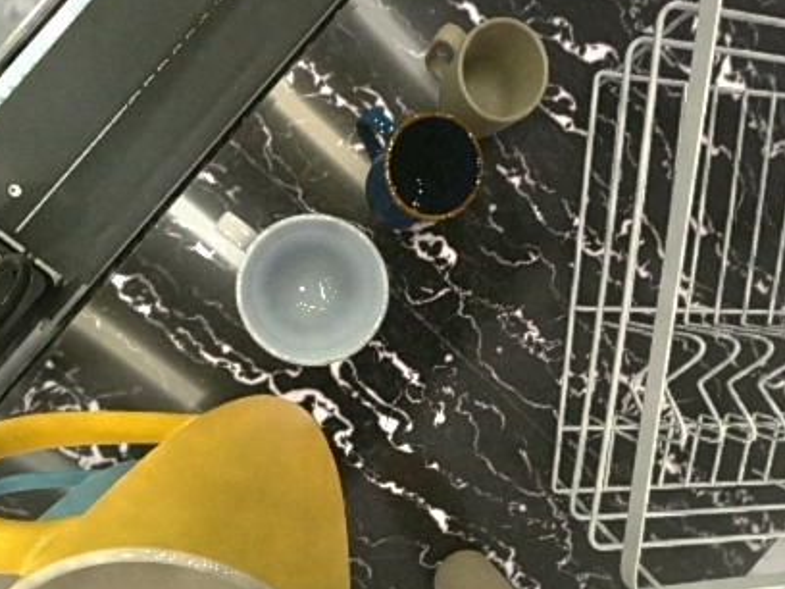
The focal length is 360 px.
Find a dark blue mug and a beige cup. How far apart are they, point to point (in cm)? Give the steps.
Dark blue mug: pixel (426, 178), depth: about 29.1 cm
Beige cup: pixel (505, 85), depth: about 28.8 cm
Offset across the image: about 9.5 cm
Depth offset = 29.1 - 28.8 = 0.3 cm
Total distance = sqrt(offset across the image^2 + depth offset^2) = sqrt(9.5^2 + 0.3^2) = 9.5 cm
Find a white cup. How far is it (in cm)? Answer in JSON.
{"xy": [304, 272], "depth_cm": 27.5}
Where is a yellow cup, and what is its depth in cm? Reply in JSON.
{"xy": [187, 524], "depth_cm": 7.4}
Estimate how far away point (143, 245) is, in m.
0.280
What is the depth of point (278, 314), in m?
0.260
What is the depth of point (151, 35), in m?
0.259
